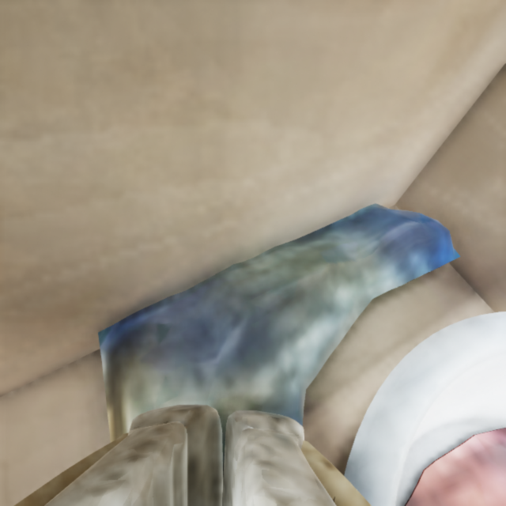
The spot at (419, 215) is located 4.5 inches from the end effector's fingertips.
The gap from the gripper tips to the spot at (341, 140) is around 3.3 inches.
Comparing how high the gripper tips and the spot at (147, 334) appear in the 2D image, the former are lower.
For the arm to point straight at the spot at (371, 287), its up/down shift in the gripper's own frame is 1.2 inches up.
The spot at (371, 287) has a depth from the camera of 4.5 inches.
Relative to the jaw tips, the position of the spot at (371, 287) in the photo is higher.
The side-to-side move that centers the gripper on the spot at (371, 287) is 2.1 inches right.
